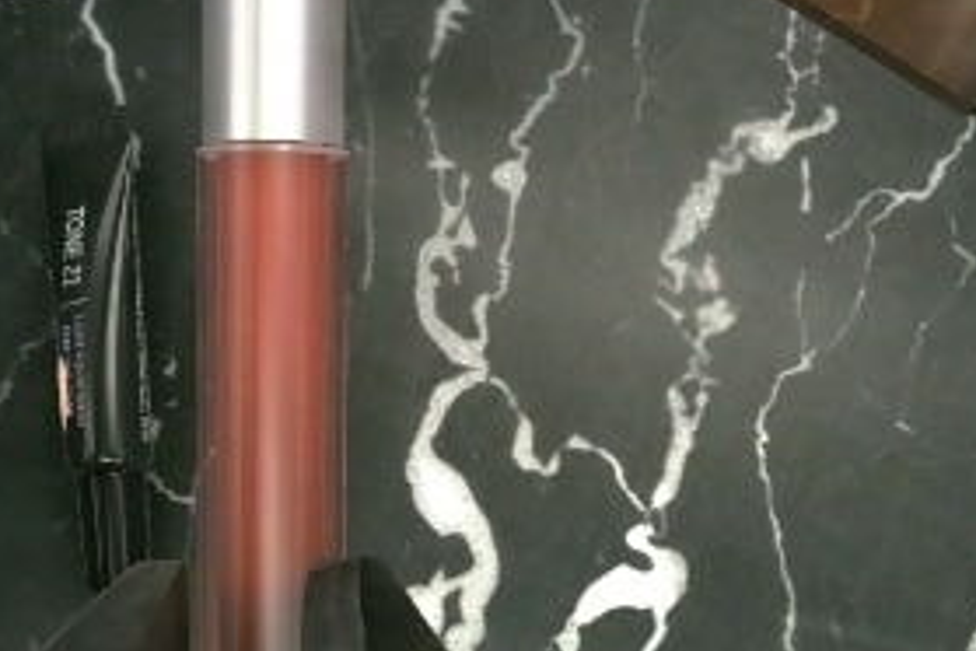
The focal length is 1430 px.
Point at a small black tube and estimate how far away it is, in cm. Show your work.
Pixel: (106, 222)
Edge pixels: (84, 112), (108, 471)
Size in the image = sqrt((108 - 84)**2 + (471 - 112)**2) = 360 px
True size ~ 7.5 cm
Distance from the camera = focal length * true size / size in the image = 1430 * 7.5 / 360 = 29.8 cm
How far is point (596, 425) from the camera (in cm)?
30.9
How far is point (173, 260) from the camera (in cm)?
30.7
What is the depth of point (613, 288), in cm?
30.9
